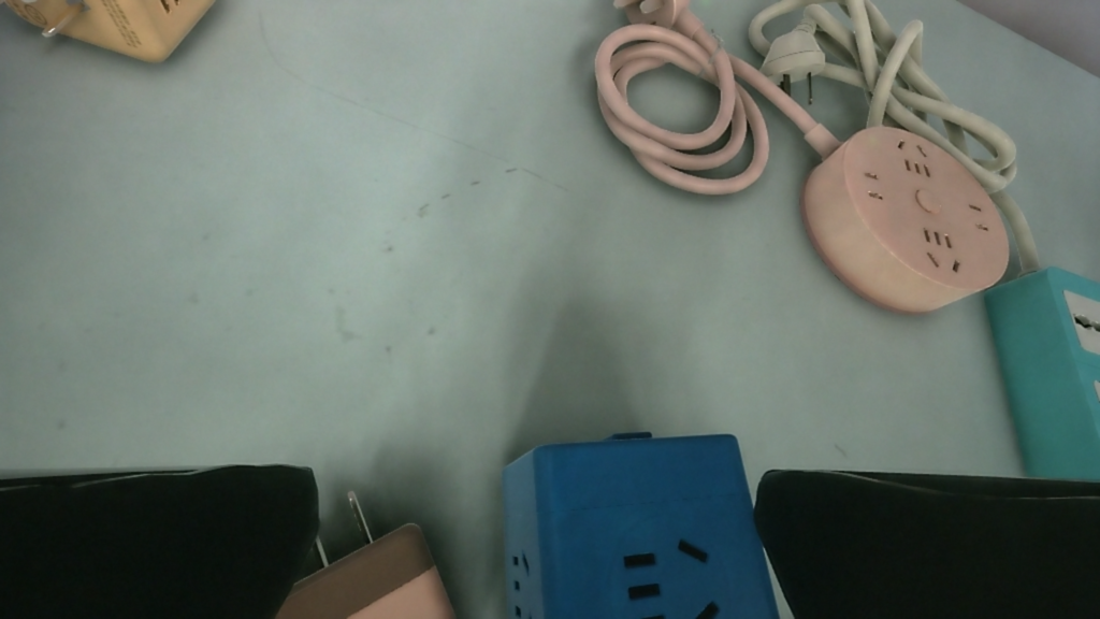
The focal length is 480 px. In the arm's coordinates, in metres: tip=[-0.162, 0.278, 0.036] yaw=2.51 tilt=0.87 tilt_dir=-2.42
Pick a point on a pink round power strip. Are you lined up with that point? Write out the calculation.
Pink round power strip: pixel (859, 210)
Spot straight below the gripper: (475, 492)
Offset right in the picture ≈ 0.174 m
Offset up in the picture ≈ 0.128 m
Picture right, in the arm's axes = (cos(yaw), sin(yaw)) = (cos(2.51), sin(2.51)) = (-0.807, 0.590)
Picture up, in the arm's axes = (-sin(yaw), cos(yaw)) = (-0.590, -0.807)
Move = offset right × picture right + offset up × picture up = 0.174 × (-0.807, 0.590) + 0.128 × (-0.590, -0.807) = (-0.216, -0.001) m
Target = tip + move = (-0.162, 0.278) + (-0.216, -0.001) = (-0.378, 0.277) m
Length of the move = √((-0.216)² + (-0.001)²) = 0.216 m
Lined up (within 0.02 m)? 0.216 ≥ 0.02, so no
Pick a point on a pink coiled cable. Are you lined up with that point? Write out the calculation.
Pink coiled cable: pixel (689, 56)
Spot straight below the gripper: (475, 492)
Offset right in the picture ≈ 0.106 m
Offset up in the picture ≈ 0.236 m
Picture right, in the arm's axes = (cos(yaw), sin(yaw)) = (cos(2.51), sin(2.51)) = (-0.807, 0.590)
Picture up, in the arm's axes = (-sin(yaw), cos(yaw)) = (-0.590, -0.807)
Move = offset right × picture right + offset up × picture up = 0.106 × (-0.807, 0.590) + 0.236 × (-0.590, -0.807) = (-0.225, -0.128) m
Target = tip + move = (-0.162, 0.278) + (-0.225, -0.128) = (-0.387, 0.150) m
Length of the move = √((-0.225)² + (-0.128)²) = 0.259 m
Lined up (within 0.02 m)? 0.259 ≥ 0.02, so no
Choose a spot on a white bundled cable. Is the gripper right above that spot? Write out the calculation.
White bundled cable: pixel (787, 67)
Spot straight below the gripper: (475, 492)
Offset right in the picture ≈ 0.159 m
Offset up in the picture ≈ 0.227 m
Picture right, in the arm's axes = (cos(yaw), sin(yaw)) = (cos(2.51), sin(2.51)) = (-0.807, 0.590)
Picture up, in the arm's axes = (-sin(yaw), cos(yaw)) = (-0.590, -0.807)
Move = offset right × picture right + offset up × picture up = 0.159 × (-0.807, 0.590) + 0.227 × (-0.590, -0.807) = (-0.262, -0.089) m
Target = tip + move = (-0.162, 0.278) + (-0.262, -0.089) = (-0.424, 0.189) m
Length of the move = √((-0.262)² + (-0.089)²) = 0.277 m
Lined up (within 0.02 m)? 0.277 ≥ 0.02, so no
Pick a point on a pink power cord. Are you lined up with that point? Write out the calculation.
Pink power cord: pixel (761, 82)
Spot straight below the gripper: (475, 492)
Offset right in the picture ≈ 0.148 m
Offset up in the picture ≈ 0.222 m
Picture right, in the arm's axes = (cos(yaw), sin(yaw)) = (cos(2.51), sin(2.51)) = (-0.807, 0.590)
Picture up, in the arm's axes = (-sin(yaw), cos(yaw)) = (-0.590, -0.807)
Move = offset right × picture right + offset up × picture up = 0.148 × (-0.807, 0.590) + 0.222 × (-0.590, -0.807) = (-0.250, -0.092) m
Target = tip + move = (-0.162, 0.278) + (-0.250, -0.092) = (-0.412, 0.186) m
Length of the move = √((-0.250)² + (-0.092)²) = 0.266 m
Lined up (within 0.02 m)? 0.266 ≥ 0.02, so no
